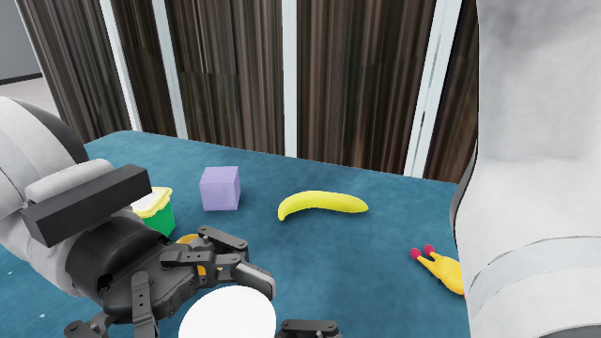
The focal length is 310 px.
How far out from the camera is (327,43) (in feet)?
3.318

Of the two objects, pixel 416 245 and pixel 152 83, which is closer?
pixel 416 245

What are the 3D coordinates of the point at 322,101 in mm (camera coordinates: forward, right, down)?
(1108, 79, -241)

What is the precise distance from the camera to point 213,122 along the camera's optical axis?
1.471 m

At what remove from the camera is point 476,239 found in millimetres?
177

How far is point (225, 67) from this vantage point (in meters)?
1.301

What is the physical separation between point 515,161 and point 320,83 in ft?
3.114

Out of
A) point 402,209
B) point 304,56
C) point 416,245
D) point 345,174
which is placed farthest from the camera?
point 304,56

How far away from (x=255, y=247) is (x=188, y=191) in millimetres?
259

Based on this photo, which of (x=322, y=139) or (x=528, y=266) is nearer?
(x=528, y=266)

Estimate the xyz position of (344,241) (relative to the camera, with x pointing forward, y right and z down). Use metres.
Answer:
(0.563, 0.080, 0.133)

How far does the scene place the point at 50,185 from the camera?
24.7cm

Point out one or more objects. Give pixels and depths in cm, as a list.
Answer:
- purple block [222,192]: 62.6 cm
- yellow rubber chicken [441,269]: 46.9 cm
- yellow banana [305,203]: 63.3 cm

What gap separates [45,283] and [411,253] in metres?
0.584

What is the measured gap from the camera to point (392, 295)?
459 mm

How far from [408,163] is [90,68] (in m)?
1.163

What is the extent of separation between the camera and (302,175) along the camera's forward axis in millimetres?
782

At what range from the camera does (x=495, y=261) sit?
0.152 m
